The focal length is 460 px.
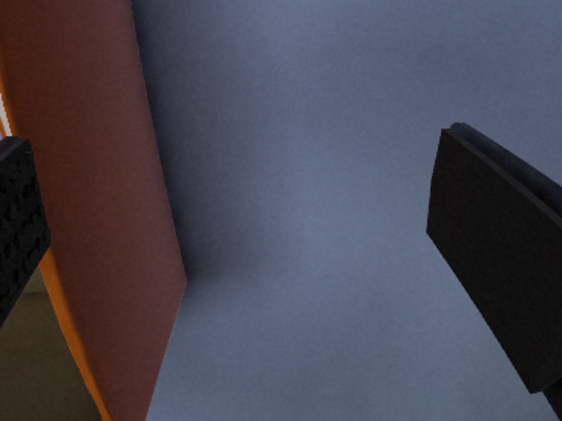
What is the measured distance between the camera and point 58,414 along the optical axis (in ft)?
0.582

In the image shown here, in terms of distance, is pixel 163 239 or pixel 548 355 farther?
pixel 163 239

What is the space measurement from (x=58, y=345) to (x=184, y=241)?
9.9 centimetres

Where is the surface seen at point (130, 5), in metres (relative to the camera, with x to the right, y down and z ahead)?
(-0.080, -0.111, 0.225)

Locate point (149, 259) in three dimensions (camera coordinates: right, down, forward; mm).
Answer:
(-62, 23, 213)

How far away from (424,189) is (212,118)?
13.3cm

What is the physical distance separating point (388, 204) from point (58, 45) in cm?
20.5

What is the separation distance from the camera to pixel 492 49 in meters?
0.242

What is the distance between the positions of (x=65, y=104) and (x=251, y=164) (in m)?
0.140

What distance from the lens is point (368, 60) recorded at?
24.3cm

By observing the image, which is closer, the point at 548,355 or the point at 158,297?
the point at 548,355

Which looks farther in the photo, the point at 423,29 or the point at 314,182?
the point at 314,182

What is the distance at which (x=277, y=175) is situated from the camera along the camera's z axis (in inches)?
10.49

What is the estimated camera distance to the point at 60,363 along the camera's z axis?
0.697 feet

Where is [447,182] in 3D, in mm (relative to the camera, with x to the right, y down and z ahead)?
(33, -5, 88)

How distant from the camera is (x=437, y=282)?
0.300 m

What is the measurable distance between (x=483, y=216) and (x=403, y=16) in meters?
0.195

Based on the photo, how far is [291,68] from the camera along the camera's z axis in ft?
0.798

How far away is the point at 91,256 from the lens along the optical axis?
14.4cm

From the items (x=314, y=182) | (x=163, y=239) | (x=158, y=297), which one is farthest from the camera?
(x=314, y=182)

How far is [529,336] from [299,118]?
20.8 cm

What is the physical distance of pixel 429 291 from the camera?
302mm

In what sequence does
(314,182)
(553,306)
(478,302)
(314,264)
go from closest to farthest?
1. (553,306)
2. (478,302)
3. (314,182)
4. (314,264)
